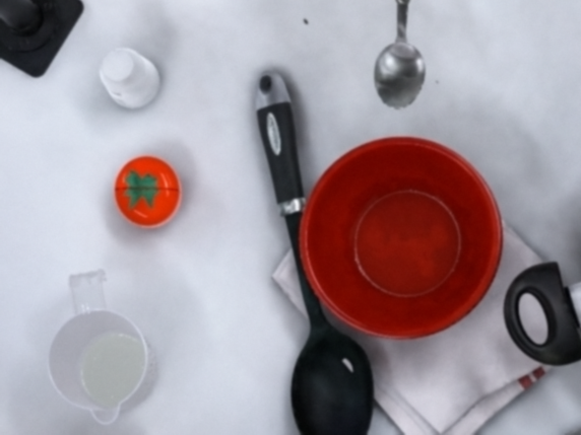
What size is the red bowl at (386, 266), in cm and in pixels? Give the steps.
Actual span ~ 16.3 cm
Edge pixels: (400, 136), (400, 338)
Span in pixels = 338 - 136 = 202 px
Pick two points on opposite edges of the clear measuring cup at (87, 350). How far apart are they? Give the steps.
Actual span ~ 8.1 cm
Edge pixels: (48, 374), (133, 323)
Span in pixels = sqrt((133 - 48)**2 + (374 - 323)**2) = 99 px
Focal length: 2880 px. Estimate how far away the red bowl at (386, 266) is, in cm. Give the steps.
Depth = focal length * actual span / span in pixels = 2880 * 16.3 / 202 = 232.4 cm
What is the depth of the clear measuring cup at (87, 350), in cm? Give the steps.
Depth = focal length * actual span / span in pixels = 2880 * 8.1 / 99 = 235.6 cm
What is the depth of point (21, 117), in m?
2.450
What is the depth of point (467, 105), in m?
2.411
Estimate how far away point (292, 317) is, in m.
2.388
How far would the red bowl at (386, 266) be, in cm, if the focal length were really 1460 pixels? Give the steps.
Depth = focal length * actual span / span in pixels = 1460 * 16.3 / 202 = 117.8 cm
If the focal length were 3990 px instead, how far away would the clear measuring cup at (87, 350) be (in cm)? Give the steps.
Depth = focal length * actual span / span in pixels = 3990 * 8.1 / 99 = 326.5 cm
